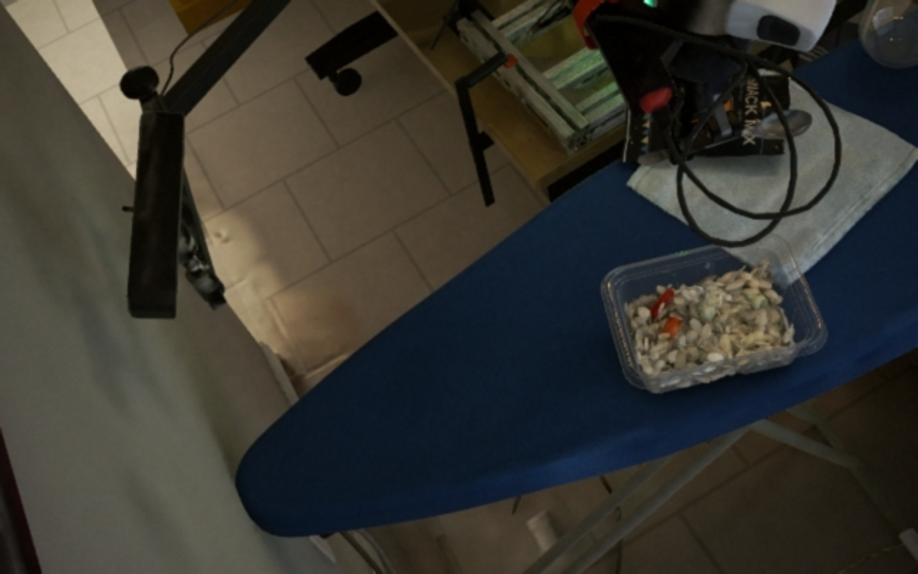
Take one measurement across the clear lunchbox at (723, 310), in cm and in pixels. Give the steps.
True size ≈ 18.6 cm
Endpoints: (613, 337), (810, 290)
Apparent size = √((810 − 613)² + (337 − 290)²) = 203 px
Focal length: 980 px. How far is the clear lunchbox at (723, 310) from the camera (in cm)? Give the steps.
Depth = focal length × true size / apparent size = 980 × 18.6 / 203 = 89.8 cm
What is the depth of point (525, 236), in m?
1.10
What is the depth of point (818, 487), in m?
1.79
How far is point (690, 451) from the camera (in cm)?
187.1
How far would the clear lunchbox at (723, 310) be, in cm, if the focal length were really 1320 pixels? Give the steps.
Depth = focal length × true size / apparent size = 1320 × 18.6 / 203 = 120.9 cm
